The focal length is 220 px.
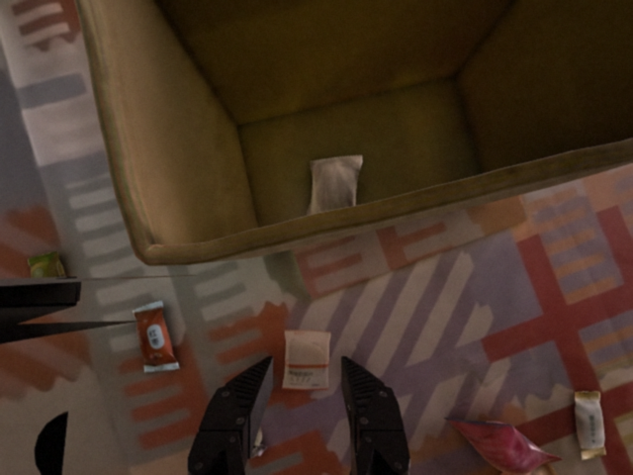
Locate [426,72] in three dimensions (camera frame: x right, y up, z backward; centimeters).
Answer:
(10.5, 15.6, -20.5)

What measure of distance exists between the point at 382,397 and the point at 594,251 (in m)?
0.262

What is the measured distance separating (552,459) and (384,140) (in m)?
0.308

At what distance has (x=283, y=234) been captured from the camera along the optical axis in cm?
6.2

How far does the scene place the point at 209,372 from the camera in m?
0.210

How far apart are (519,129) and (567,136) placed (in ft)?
0.112

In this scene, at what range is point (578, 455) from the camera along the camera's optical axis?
0.206 metres

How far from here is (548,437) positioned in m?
0.207

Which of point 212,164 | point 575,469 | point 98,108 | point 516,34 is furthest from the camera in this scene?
point 575,469

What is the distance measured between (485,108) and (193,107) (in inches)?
9.35

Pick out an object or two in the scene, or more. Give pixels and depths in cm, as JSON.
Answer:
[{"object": "red candy packet", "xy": [160, 352], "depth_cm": 19.7}, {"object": "pink snack bag", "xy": [489, 442], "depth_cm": 18.0}]

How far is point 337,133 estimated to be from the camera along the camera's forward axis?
216mm

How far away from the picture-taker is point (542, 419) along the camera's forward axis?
0.208 m

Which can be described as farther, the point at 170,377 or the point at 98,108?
the point at 170,377

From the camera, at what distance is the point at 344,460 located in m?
0.206

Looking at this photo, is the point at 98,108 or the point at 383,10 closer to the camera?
the point at 98,108

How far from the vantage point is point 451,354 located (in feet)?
0.690

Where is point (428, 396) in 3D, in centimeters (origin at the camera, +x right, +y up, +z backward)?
(10.8, -15.3, -20.9)
